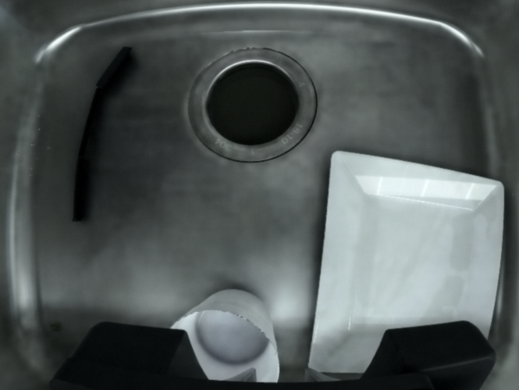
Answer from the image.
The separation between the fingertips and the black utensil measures 0.303 m.
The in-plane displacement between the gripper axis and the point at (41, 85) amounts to 0.268 m to the left and 0.187 m up.
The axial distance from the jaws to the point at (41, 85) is 0.169 m.
